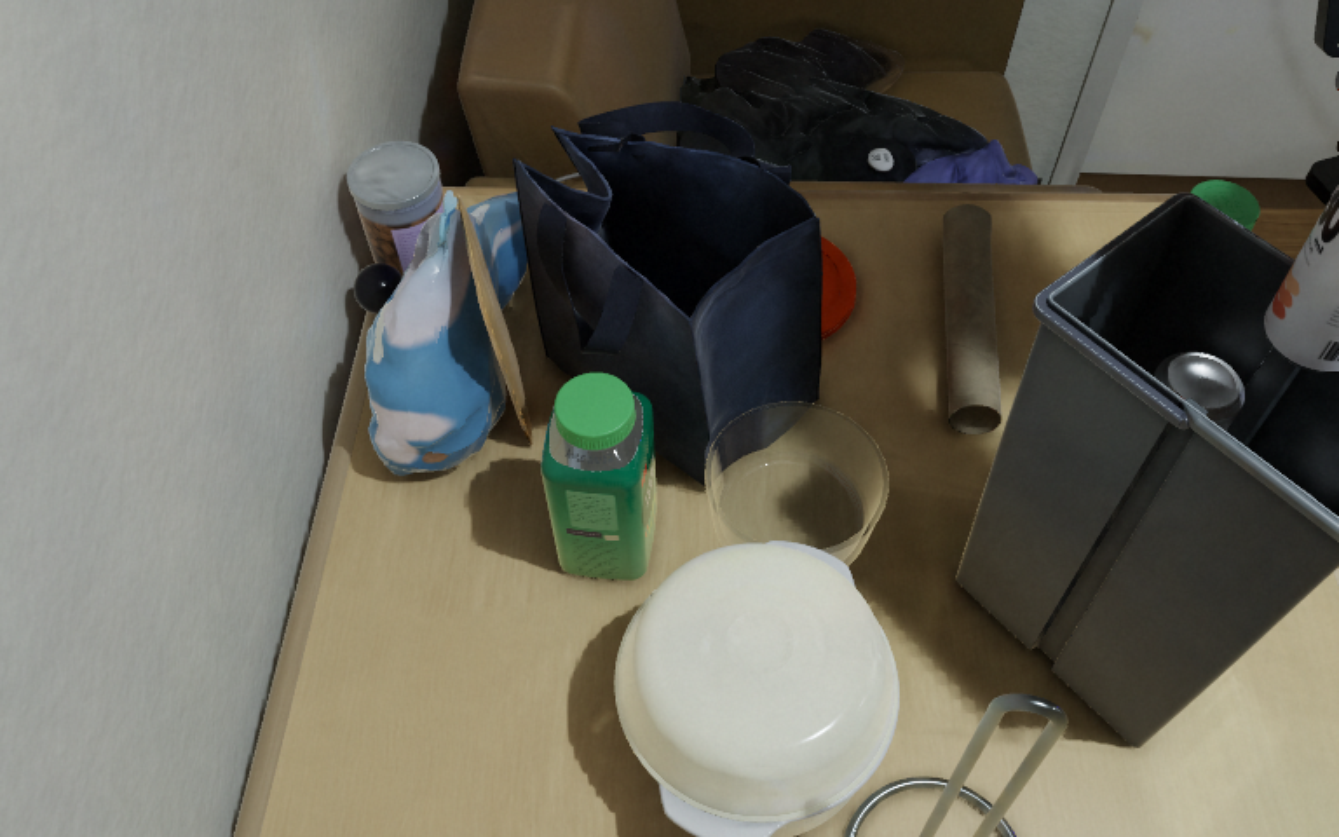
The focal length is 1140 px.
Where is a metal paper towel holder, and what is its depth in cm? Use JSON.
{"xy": [985, 724], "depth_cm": 60.0}
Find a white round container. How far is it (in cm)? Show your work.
Position in the image: (708, 686)
Edge pixels: (659, 586), (857, 785)
Span in the image = √((857 − 659)² + (785 − 586)²) = 281 px
True span ≈ 18.9 cm
Depth = focal length × true span ÷ span in the image = 1140 × 18.9 ÷ 281 = 76.7 cm
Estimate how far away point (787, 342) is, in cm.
95.8
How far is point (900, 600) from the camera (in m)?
0.948
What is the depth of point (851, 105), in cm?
157.3
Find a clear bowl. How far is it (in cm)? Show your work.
Position in the image: (836, 497)
Edge pixels: (706, 465), (887, 493)
Span in the image = √((887 − 706)² + (493 − 465)²) = 183 px
True span ≈ 14.9 cm
Depth = focal length × true span ÷ span in the image = 1140 × 14.9 ÷ 183 = 92.8 cm
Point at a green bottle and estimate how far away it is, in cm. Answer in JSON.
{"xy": [604, 471], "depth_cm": 83.0}
